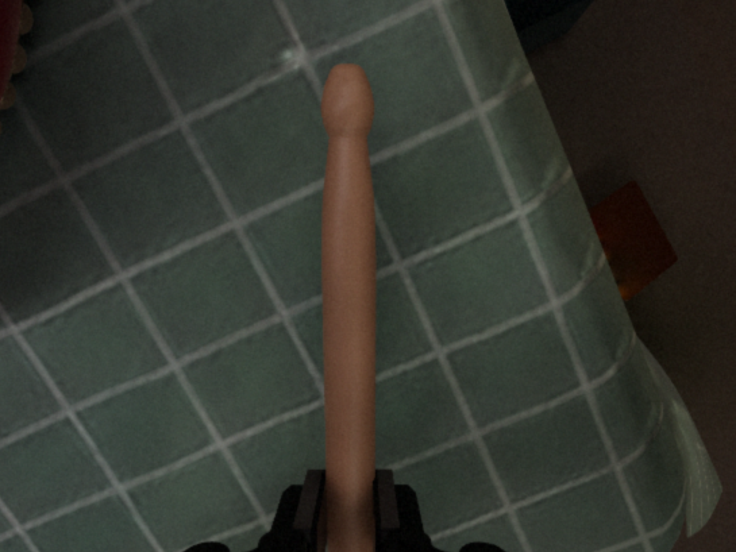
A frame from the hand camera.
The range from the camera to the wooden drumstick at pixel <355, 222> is 14.8 centimetres.
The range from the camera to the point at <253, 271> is 20.7 centimetres.
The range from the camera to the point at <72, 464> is 22.5 centimetres.
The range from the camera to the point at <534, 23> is 72.9 centimetres.
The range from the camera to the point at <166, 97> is 19.1 centimetres.
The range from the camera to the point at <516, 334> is 21.5 centimetres.
